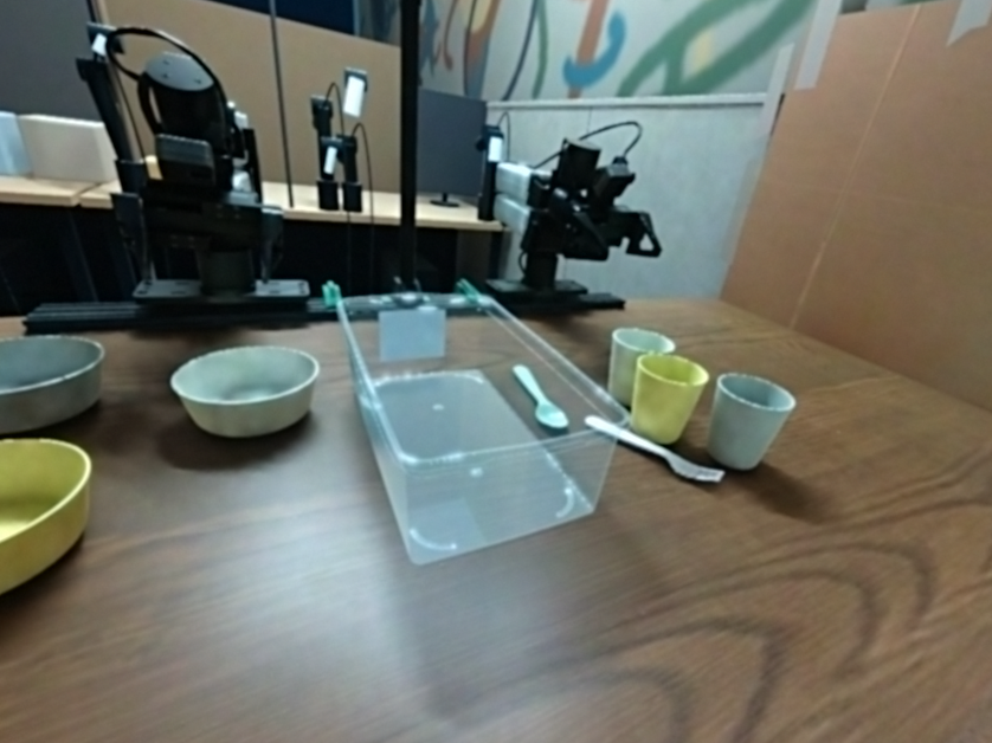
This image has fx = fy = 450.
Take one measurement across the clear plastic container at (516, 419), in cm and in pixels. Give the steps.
True size ≈ 19.4 cm
Edges: (369, 437), (580, 372)
Apparent size = √((580 - 369)² + (437 - 372)²) = 221 px
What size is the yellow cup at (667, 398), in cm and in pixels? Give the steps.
True size ≈ 10.4 cm
Edges: (660, 443), (675, 356)
Apparent size = √((675 - 660)² + (443 - 356)²) = 88 px
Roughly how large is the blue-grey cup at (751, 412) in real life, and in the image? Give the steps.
True size ≈ 10.3 cm
Edges: (740, 468), (759, 378)
Apparent size = √((759 - 740)² + (468 - 378)²) = 92 px
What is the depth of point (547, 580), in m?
0.327
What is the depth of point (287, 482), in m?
0.378
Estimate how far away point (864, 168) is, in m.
0.862
